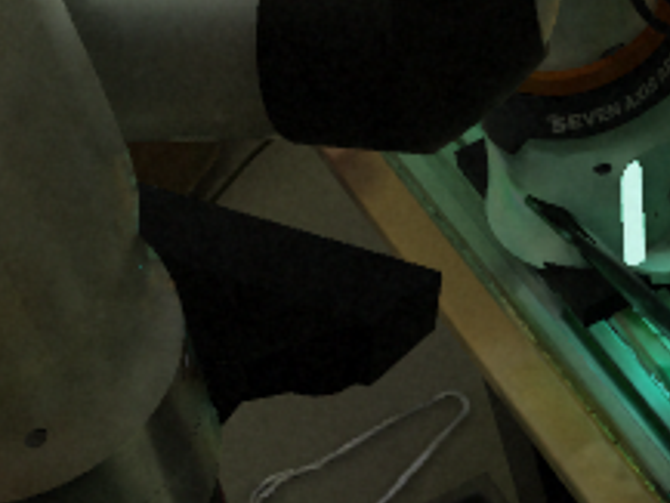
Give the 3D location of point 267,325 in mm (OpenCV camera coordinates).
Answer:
(-18, 20, 499)

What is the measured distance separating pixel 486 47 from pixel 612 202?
727mm

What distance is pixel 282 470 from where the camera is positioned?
219.6cm

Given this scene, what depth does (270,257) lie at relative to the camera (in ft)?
1.71

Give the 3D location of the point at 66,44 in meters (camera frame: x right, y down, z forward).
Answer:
(-0.054, -0.042, 0.377)

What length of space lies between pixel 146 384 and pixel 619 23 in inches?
26.91

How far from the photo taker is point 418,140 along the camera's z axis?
1.417 feet

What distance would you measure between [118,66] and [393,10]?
0.07 m

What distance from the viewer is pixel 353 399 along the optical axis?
2243mm

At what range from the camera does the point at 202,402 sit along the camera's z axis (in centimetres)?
45.8

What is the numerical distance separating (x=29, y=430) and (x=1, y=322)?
0.04 m

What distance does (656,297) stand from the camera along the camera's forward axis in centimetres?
111.5

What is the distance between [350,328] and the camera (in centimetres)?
49.2

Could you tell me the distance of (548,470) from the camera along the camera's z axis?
4.398ft

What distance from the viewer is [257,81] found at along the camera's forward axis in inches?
16.70

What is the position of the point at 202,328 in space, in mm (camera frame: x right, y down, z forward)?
(-36, 21, 505)
